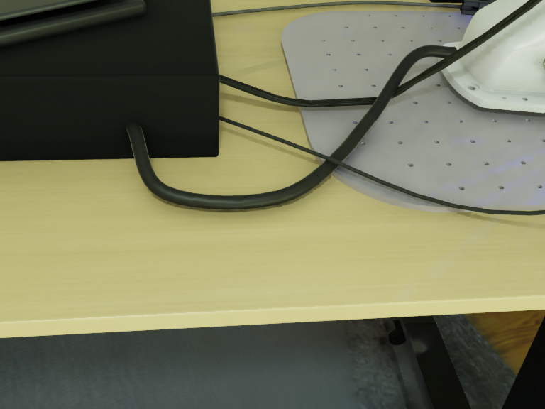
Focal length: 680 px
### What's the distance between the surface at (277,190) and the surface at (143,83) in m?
0.150 m.

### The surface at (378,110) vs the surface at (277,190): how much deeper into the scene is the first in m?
0.096 m.

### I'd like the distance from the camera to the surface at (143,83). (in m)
0.594 m.

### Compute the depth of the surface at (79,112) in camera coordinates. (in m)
0.605 m.

